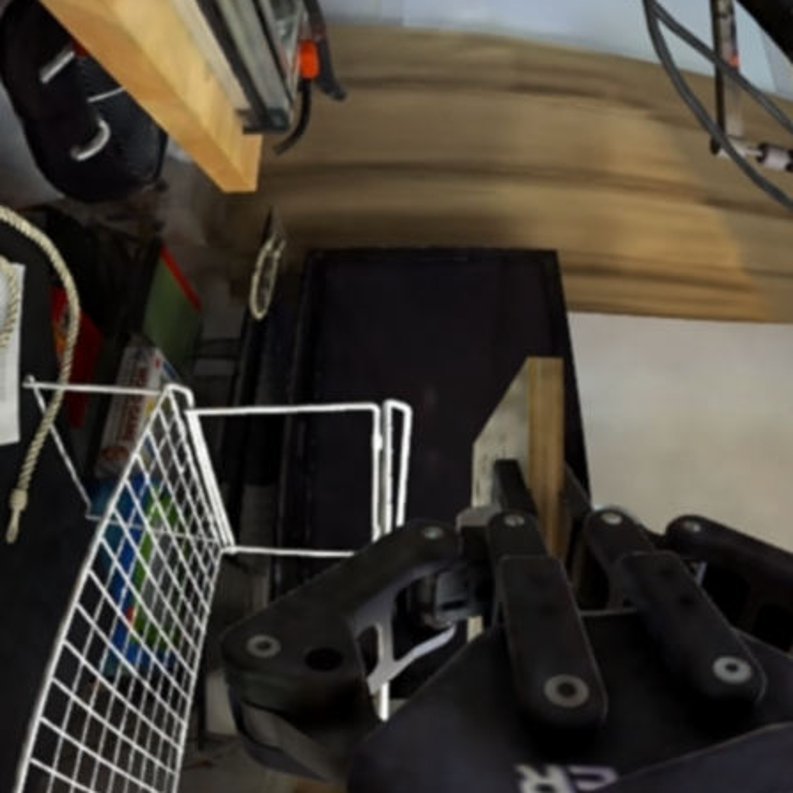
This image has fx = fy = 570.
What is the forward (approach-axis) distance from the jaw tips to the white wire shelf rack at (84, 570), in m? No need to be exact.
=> 0.12
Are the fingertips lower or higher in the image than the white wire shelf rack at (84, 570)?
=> higher
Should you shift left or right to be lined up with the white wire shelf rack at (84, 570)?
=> left
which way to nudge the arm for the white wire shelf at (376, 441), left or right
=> left
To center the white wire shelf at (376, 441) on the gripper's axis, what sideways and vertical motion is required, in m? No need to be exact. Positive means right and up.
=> -0.07, -0.11
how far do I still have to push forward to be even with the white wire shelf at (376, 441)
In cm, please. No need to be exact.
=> 33
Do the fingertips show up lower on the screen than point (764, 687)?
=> no
